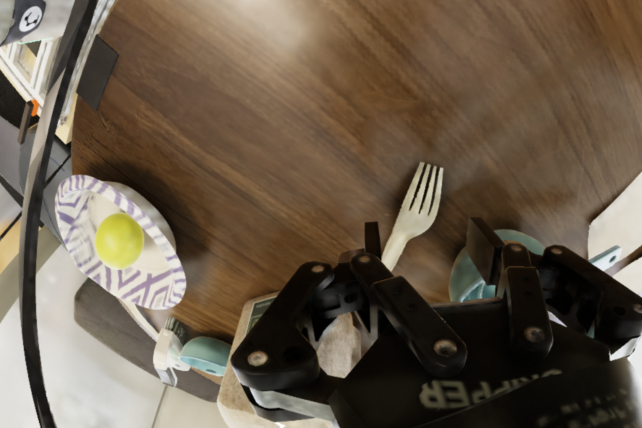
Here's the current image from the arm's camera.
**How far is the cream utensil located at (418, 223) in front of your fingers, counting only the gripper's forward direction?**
39 mm.

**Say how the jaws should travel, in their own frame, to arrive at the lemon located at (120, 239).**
222 mm left / 19 mm down / 14 mm forward.

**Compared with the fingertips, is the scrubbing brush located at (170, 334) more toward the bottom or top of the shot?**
Bottom.

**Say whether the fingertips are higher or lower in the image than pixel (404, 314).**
Higher.

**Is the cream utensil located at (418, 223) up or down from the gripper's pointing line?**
Down.

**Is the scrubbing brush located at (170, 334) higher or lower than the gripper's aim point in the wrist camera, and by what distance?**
169 mm down.

